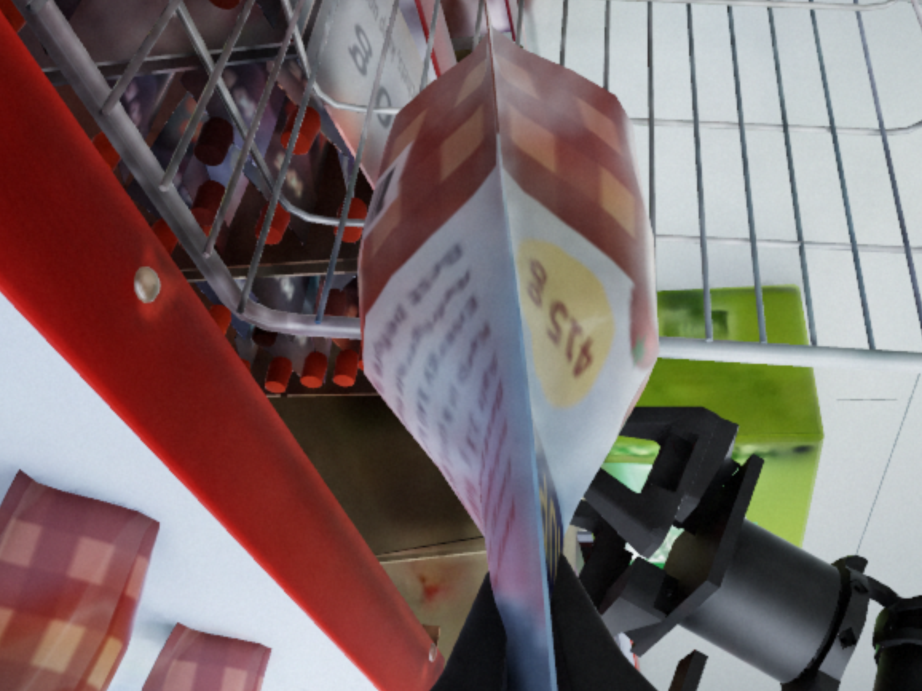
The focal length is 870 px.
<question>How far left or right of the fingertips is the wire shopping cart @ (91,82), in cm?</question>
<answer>11.6 left</answer>
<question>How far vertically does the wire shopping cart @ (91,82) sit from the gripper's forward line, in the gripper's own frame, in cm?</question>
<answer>5.2 up</answer>
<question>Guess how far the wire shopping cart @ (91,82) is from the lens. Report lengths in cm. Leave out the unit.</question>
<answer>23.6</answer>
